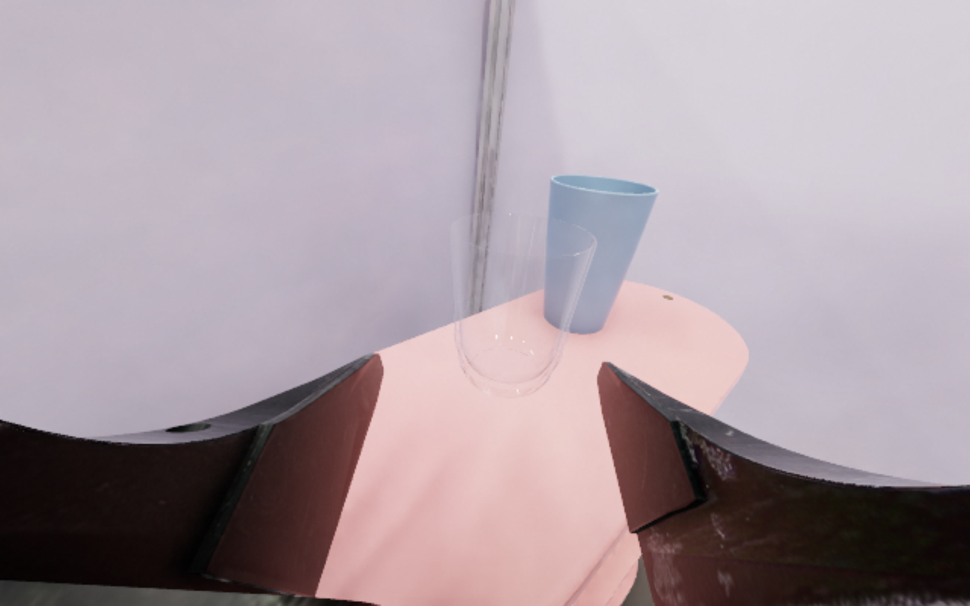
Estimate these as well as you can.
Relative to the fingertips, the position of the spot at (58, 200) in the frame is higher.
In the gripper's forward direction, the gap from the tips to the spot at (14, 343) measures 4.6 centimetres.
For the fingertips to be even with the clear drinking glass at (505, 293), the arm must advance 4.5 centimetres.
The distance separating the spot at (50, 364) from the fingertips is 33.1 centimetres.
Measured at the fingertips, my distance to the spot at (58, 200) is 31.1 centimetres.
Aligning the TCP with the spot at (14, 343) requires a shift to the left.
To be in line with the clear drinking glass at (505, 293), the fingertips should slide 0.7 centimetres to the right.
